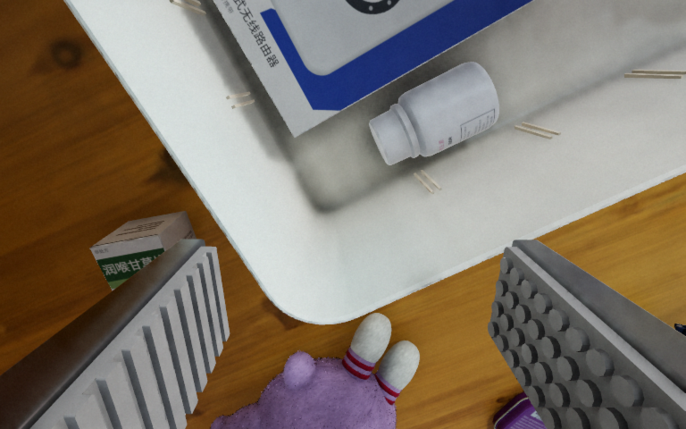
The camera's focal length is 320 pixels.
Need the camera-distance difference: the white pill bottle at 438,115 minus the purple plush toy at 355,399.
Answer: about -2.1 in
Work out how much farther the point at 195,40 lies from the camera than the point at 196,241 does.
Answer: about 2.4 in
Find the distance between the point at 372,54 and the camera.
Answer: about 5.1 in
